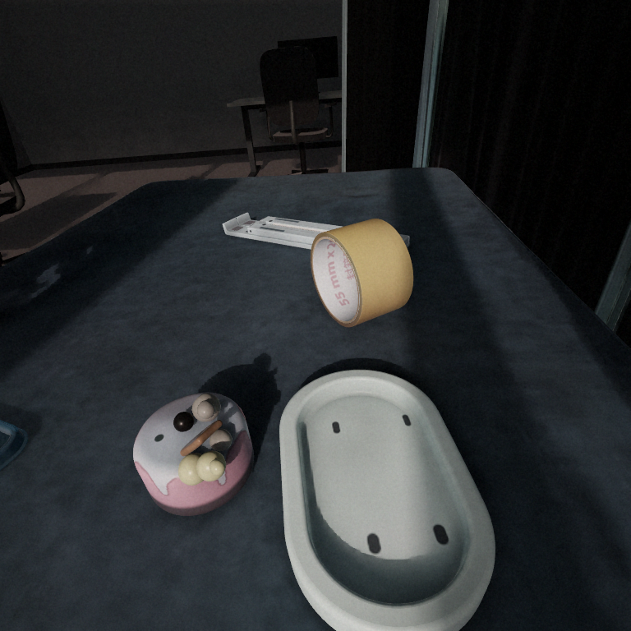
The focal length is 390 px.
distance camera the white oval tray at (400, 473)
0.224 meters

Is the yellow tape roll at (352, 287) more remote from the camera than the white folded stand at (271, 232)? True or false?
false

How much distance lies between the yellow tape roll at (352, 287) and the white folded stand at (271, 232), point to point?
0.200 meters

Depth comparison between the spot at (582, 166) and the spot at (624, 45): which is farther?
the spot at (582, 166)

